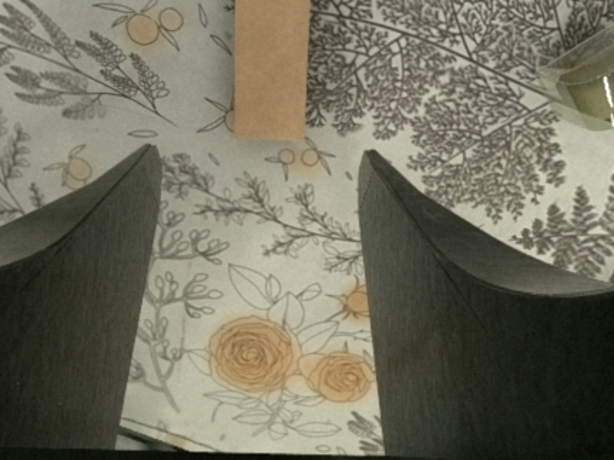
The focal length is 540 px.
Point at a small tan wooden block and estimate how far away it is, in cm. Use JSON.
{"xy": [261, 19], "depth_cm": 18.0}
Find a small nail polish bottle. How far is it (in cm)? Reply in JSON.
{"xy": [587, 66], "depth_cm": 17.6}
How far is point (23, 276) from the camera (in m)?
0.070
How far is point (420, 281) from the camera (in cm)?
8.9
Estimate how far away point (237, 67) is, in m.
0.184
